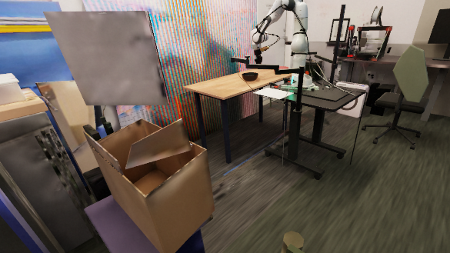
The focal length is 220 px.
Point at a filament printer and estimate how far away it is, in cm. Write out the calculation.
Location: (358, 54)
Edge pixels: (349, 31), (386, 43)
Size in pixels = √((386 − 349)² + (43 − 31)²) = 39 px
Physical size ≈ 49.9 cm
Distance from the camera = focal length × physical size ÷ size in pixels = 220 × 49.9 ÷ 39 = 281.5 cm
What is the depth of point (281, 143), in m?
2.570
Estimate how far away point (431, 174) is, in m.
1.958
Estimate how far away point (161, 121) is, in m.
2.298
